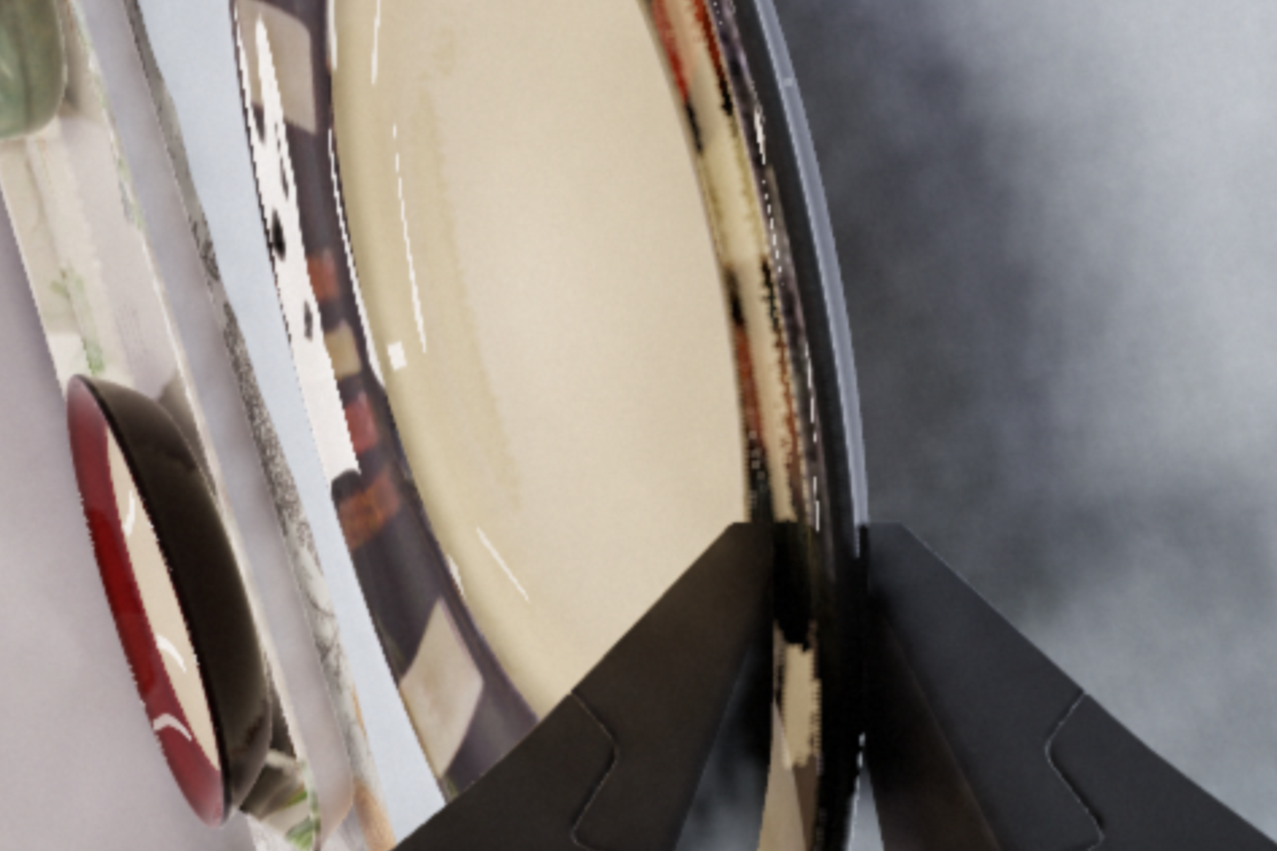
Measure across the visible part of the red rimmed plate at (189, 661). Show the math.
True size ≈ 17.7 cm
Edge pixels: (111, 382), (241, 804)
Size in pixels = √((241 − 111)² + (804 − 382)²) = 442 px
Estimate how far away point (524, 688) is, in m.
0.209
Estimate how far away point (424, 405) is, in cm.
24.5
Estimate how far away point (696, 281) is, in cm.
14.3
